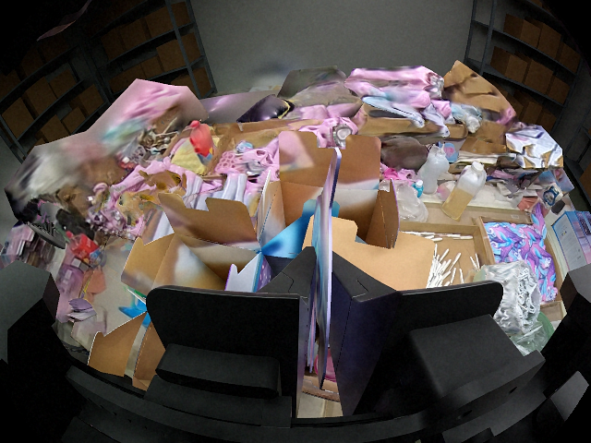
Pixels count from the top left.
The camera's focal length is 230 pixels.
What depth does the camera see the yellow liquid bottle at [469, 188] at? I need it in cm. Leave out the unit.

55.9

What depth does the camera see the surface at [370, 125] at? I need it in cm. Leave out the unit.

67.1

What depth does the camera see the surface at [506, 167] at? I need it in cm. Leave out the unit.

64.1

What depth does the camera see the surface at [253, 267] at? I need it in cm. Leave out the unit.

20.9

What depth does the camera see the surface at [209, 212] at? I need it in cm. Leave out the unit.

21.5

